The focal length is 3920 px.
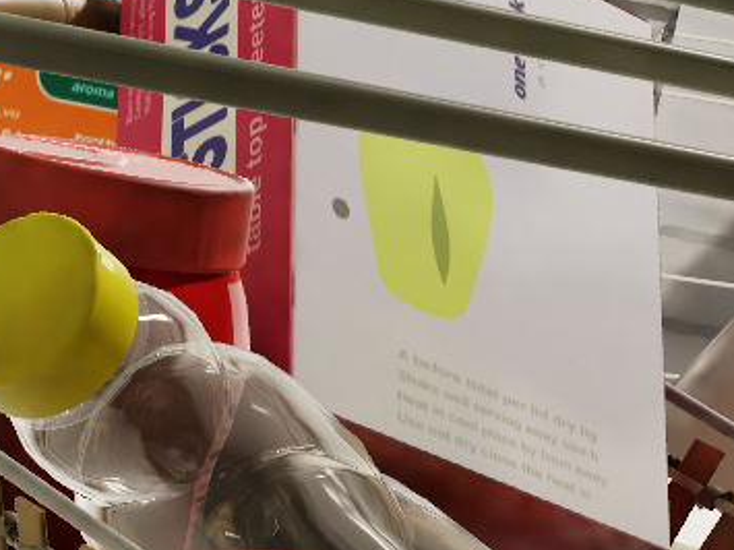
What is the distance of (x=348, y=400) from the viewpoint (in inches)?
34.53

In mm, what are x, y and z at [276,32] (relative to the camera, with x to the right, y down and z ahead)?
(-21, -57, 912)

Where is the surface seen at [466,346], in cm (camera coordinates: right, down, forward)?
(2.3, 1.7, 91.1)

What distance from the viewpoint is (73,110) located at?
133.8cm

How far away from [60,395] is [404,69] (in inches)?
9.36

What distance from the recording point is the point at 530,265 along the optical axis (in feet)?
3.07

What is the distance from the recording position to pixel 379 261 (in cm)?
90.0

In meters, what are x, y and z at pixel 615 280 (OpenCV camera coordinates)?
(0.060, 0.001, 0.956)

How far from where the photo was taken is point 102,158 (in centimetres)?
85.0

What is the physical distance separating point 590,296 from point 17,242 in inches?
10.12

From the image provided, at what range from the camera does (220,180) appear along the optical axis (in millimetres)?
855

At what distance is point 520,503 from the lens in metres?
0.91

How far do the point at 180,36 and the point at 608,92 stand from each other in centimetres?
11.2

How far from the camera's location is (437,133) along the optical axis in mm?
233

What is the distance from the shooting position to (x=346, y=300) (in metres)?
0.89
